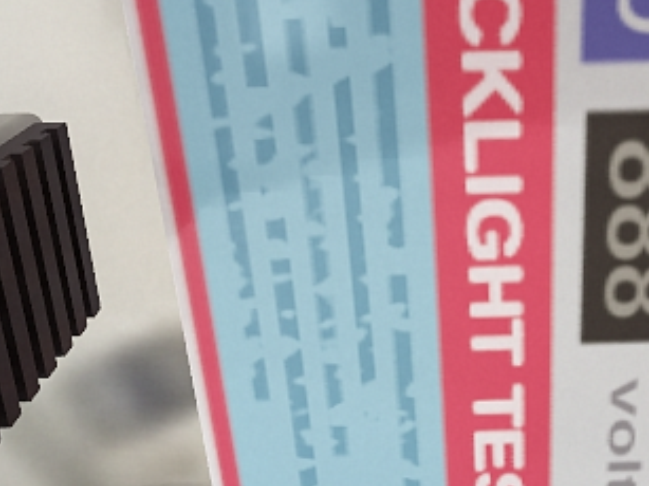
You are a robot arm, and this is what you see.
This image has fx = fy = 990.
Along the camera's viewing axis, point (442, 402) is 10.1 centimetres out.
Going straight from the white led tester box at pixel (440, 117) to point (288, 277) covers 2.2 centimetres.
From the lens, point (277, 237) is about 9.5 centimetres away.
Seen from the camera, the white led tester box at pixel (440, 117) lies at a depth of 8.8 centimetres.
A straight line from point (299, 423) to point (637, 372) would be 3.5 centimetres long.
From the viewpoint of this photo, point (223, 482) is 10.9 centimetres away.
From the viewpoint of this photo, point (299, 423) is 10.4 centimetres away.
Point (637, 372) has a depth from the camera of 9.6 centimetres.
